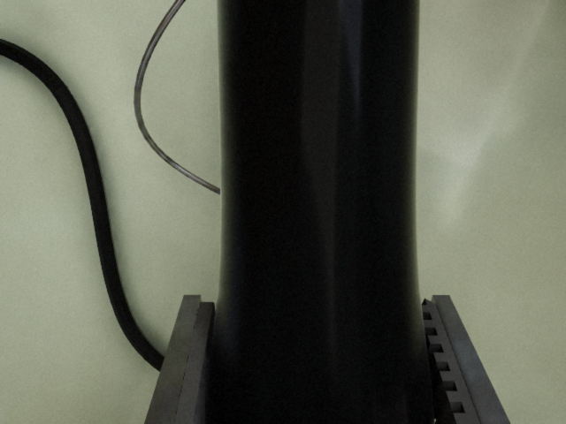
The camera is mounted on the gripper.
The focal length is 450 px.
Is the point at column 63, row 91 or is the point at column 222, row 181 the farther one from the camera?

The point at column 63, row 91

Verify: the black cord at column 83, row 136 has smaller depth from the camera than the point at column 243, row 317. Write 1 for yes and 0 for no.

0

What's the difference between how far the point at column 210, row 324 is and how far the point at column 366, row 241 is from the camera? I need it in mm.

Roughly 21 millimetres

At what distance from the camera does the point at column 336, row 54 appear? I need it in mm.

Roughly 66 millimetres

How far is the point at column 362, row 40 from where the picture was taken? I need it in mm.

Roughly 67 millimetres

